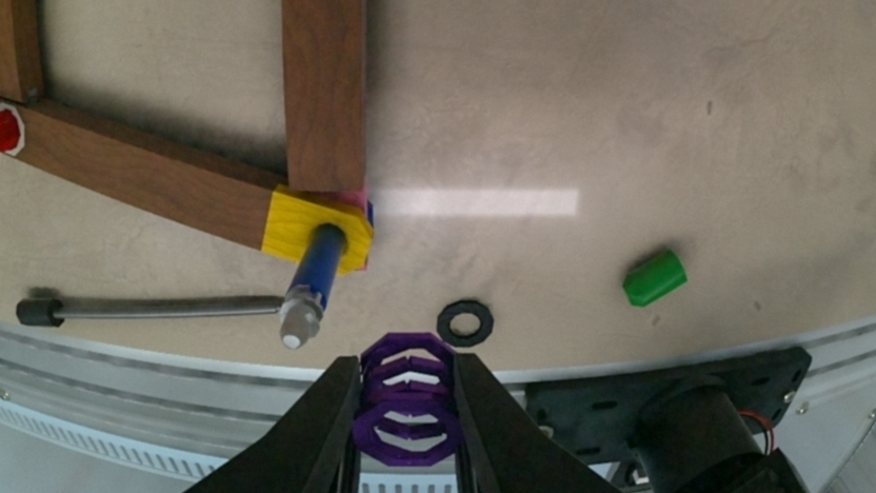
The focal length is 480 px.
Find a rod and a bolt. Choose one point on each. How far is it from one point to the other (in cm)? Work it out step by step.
Rod: at (42, 308), depth ≈ 20.4 cm
Bolt: at (303, 319), depth ≈ 12.2 cm
Offset across the image ≈ 17.9 cm
Depth offset = 20.4 − 12.2 = 8.2 cm
Distance = √(offset across the image² + depth offset²) = √(17.9² + 8.2²) = 19.7 cm
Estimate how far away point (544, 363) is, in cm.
22.2
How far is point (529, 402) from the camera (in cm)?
22.4
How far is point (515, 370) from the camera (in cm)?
22.3
